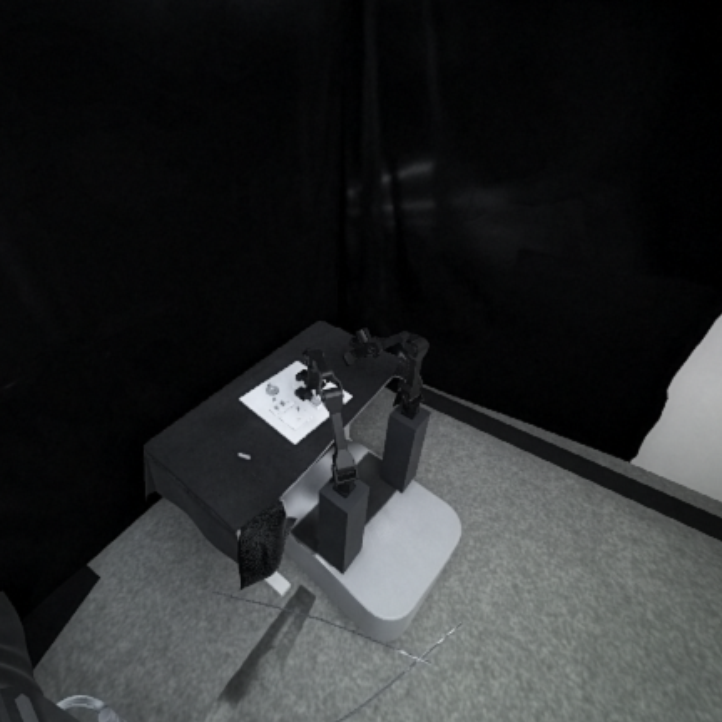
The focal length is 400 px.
- How far does the spot at <639, 537> lie from the point of view of this shot?
- 2.39 m.
- Compute the norm of the vector from the dark cloth near <39, 619> to the spot at <440, 492>.
- 2.10 m.
- From the viewpoint of this shot, is the dark cloth near <39, 619> under 1 m away?
- No.
- Depth order question: does the spot at <301, 555> come after the spot at <465, 401> going away from the camera?
- No.
